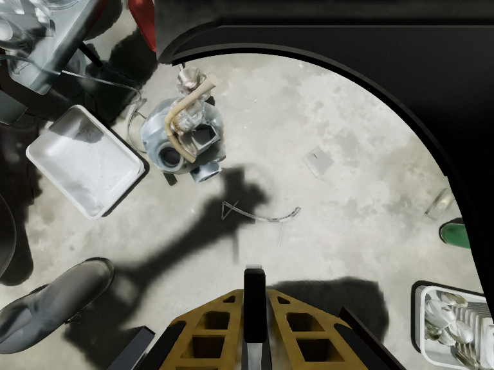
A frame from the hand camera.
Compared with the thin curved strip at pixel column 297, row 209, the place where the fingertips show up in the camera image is lower.
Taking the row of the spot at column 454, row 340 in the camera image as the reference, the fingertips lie above it.
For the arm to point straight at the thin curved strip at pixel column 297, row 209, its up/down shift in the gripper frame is 90 mm down.
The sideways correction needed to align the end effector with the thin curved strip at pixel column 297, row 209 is 148 mm right.
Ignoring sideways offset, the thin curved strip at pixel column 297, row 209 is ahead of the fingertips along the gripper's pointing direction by 372 mm.
